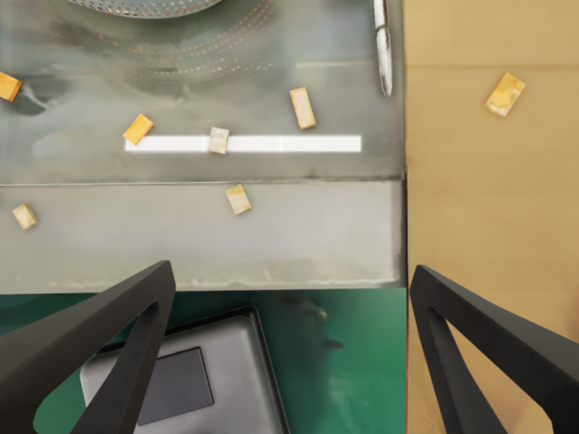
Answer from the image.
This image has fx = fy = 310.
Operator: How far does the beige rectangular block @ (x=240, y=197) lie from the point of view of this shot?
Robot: 224 mm
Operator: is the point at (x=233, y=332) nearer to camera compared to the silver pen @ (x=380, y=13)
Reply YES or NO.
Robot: NO
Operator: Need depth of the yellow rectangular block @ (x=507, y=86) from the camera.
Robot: 219 mm
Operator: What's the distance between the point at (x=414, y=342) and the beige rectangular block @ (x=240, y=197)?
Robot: 158 mm
